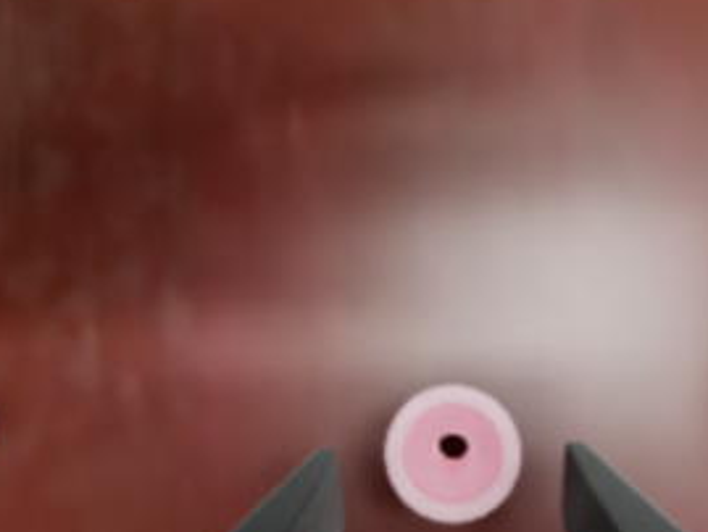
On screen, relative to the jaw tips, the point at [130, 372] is higher.
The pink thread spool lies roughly 1 centimeter from the fingertips.
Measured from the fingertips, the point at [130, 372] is 8 centimeters away.
